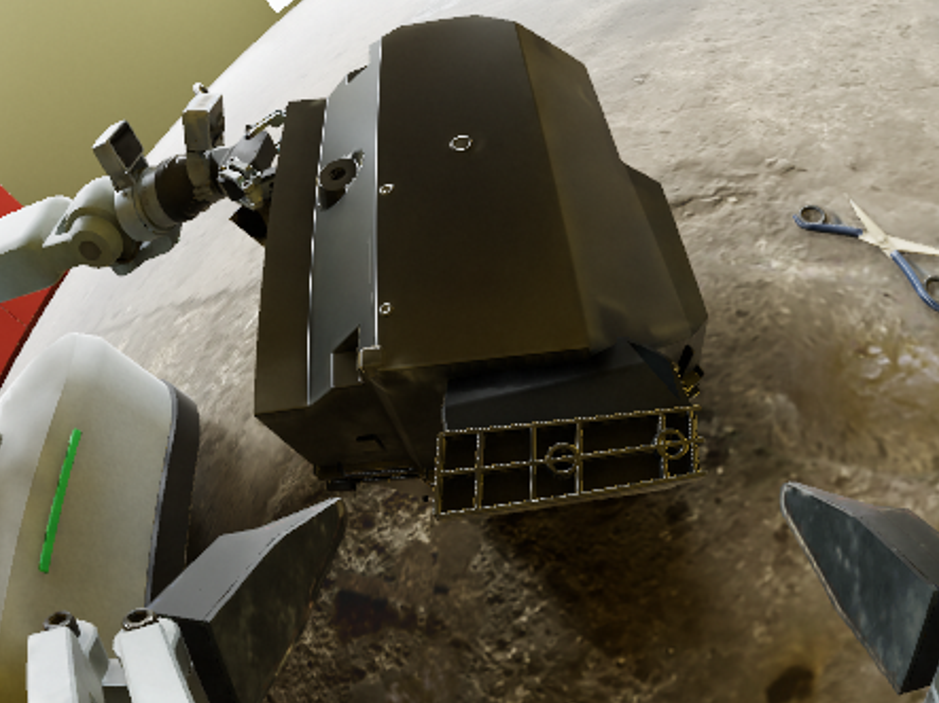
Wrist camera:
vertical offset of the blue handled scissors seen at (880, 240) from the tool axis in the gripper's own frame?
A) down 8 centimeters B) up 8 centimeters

B)

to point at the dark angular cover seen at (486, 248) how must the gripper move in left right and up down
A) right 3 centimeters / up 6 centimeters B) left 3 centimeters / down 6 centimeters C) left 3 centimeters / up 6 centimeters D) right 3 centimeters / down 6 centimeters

C)

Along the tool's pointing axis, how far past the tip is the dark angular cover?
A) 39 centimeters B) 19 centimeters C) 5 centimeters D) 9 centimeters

D)

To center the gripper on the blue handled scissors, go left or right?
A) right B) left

A)

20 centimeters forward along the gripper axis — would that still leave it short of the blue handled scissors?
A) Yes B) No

A)

